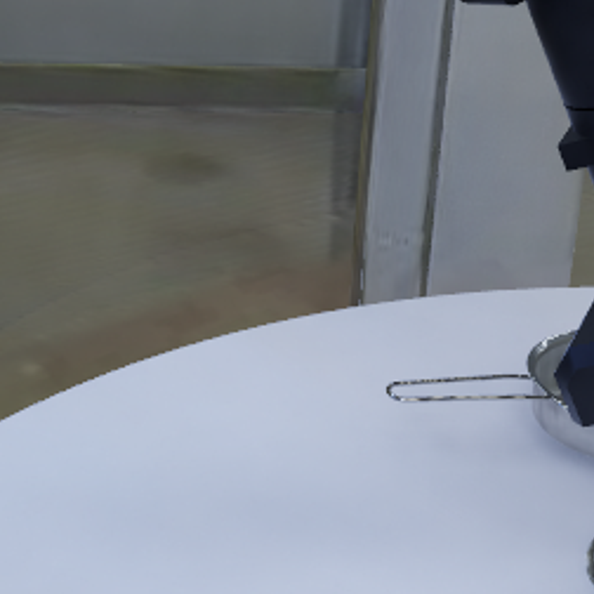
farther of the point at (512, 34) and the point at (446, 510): the point at (512, 34)
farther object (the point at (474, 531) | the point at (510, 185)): the point at (510, 185)
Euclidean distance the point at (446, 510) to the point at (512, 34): 110.4 centimetres
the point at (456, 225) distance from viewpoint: 180.3 centimetres
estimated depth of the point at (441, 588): 64.1 centimetres
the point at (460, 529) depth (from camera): 68.1 centimetres
